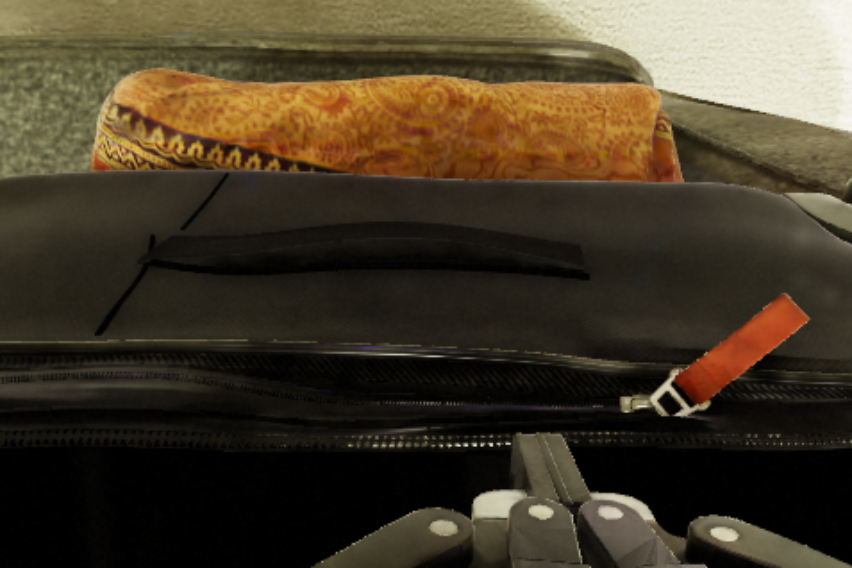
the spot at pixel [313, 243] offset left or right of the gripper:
left by 6.9 centimetres
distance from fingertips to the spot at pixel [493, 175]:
25.7 centimetres
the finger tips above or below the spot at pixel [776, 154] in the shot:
below
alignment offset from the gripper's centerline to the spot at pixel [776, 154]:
right by 24.0 centimetres, up by 7.6 centimetres
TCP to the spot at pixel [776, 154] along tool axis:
36.9 centimetres
